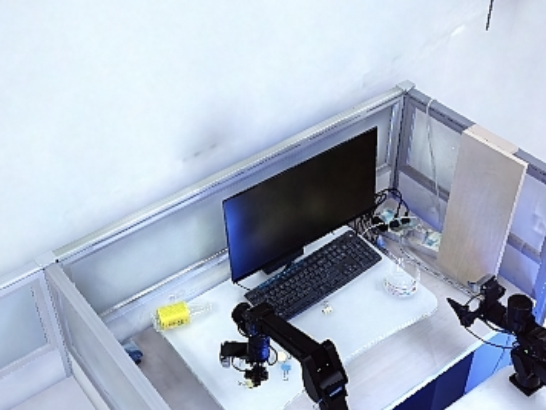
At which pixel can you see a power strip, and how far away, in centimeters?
[428,241], 259.7 centimeters

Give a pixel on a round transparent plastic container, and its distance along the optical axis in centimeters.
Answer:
(402, 284), 234.4 centimeters

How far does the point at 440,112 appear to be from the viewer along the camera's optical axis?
2.430 meters

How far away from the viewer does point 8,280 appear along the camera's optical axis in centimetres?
189.0

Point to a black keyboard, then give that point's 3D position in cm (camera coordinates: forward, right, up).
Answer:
[351, 251], at (248.6, 24.5, -14.4)

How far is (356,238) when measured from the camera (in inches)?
99.12

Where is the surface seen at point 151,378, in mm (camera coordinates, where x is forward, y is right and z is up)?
(2212, -348, -494)

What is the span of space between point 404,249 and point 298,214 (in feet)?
1.556

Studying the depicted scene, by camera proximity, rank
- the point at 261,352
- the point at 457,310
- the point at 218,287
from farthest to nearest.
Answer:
the point at 218,287, the point at 457,310, the point at 261,352

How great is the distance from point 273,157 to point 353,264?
17.34 inches

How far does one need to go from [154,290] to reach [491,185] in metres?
1.000

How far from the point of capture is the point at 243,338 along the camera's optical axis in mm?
2261

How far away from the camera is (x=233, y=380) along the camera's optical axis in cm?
215.6

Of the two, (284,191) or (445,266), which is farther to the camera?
(445,266)

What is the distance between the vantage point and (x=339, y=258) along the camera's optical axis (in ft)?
8.065

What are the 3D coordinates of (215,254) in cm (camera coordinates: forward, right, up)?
(236.6, -17.6, -15.0)

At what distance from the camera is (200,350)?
222.6 centimetres

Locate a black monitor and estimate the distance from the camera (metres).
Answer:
(273, 201), 2.229 metres

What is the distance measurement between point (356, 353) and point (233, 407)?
38.8 centimetres

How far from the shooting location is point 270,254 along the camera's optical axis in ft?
7.695

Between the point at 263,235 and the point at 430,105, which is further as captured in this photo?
the point at 430,105
